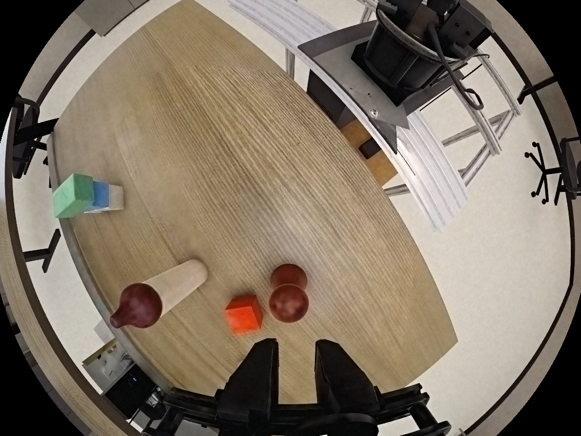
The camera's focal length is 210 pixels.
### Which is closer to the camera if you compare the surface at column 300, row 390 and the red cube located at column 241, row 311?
The red cube located at column 241, row 311.

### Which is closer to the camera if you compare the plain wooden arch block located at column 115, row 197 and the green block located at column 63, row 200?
The green block.

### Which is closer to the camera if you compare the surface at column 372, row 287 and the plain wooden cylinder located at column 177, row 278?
The plain wooden cylinder located at column 177, row 278.

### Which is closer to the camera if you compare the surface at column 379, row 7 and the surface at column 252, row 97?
The surface at column 379, row 7.

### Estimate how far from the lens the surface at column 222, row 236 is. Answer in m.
0.209 m.

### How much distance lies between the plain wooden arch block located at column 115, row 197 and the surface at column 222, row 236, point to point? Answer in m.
0.152 m.

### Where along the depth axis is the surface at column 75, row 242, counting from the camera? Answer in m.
0.209 m.

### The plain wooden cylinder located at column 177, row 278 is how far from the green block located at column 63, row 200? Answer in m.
0.157 m.

